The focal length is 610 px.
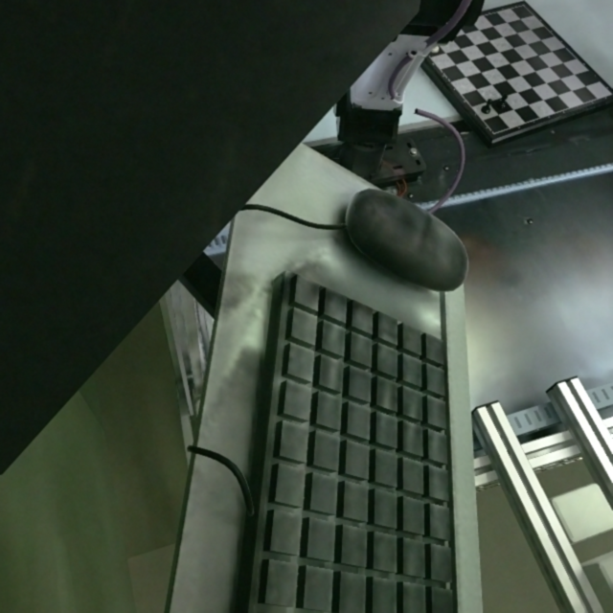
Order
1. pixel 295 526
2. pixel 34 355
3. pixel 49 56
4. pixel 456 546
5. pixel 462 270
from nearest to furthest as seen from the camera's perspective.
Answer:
pixel 49 56, pixel 34 355, pixel 295 526, pixel 456 546, pixel 462 270

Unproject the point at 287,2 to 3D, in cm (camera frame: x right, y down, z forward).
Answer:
(-0.7, -10.9, 21.8)

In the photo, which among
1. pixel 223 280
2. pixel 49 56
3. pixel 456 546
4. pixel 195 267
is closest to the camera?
pixel 49 56

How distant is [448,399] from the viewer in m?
0.409

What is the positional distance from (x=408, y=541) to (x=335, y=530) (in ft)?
0.149

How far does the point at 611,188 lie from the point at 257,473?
2.903 ft

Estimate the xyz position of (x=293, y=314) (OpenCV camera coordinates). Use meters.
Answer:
(-0.007, 0.004, 0.332)

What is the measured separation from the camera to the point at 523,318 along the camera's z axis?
32.84 inches

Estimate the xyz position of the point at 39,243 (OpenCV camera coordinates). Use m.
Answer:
(-0.068, -0.016, 0.156)

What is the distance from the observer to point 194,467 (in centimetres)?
28.8

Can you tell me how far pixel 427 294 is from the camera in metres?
0.444

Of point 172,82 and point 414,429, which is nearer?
point 172,82

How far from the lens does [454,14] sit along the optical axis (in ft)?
1.743

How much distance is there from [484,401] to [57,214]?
69.1 cm

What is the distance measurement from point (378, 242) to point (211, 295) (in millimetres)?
136

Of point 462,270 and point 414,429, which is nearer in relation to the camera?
point 414,429

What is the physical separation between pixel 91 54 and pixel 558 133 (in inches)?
39.91

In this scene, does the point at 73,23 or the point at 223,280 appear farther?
the point at 223,280

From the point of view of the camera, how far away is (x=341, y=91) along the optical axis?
0.987 feet

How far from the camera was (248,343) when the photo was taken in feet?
1.090

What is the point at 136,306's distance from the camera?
0.210 meters

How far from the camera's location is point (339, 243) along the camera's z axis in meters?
0.406

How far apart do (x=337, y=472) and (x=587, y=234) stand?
2.460ft
